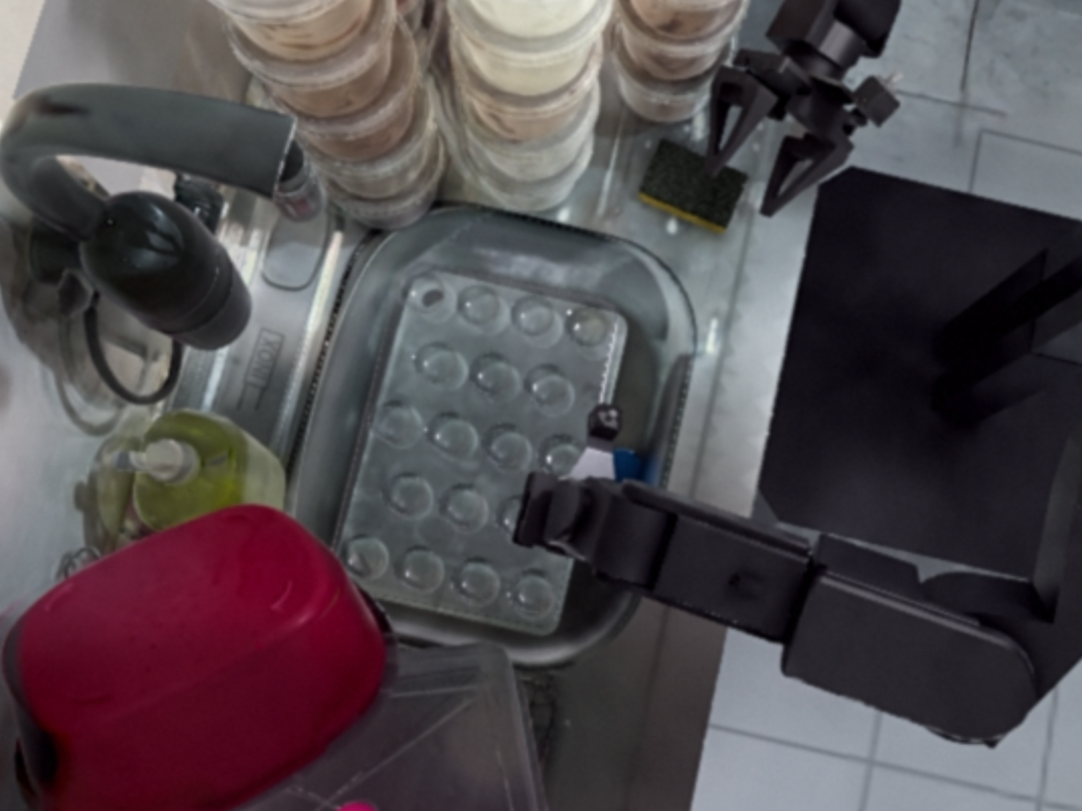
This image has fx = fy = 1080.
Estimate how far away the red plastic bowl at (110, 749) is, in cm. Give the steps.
True size ≈ 23.8 cm
Edge pixels: (14, 755), (368, 594)
Apparent size = √((368 − 14)² + (755 − 594)²) = 389 px
Distance = focal length × true size / apparent size = 1080 × 23.8 / 389 = 66.1 cm
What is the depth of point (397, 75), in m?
0.815
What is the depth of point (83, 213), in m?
0.625
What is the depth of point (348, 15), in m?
0.706
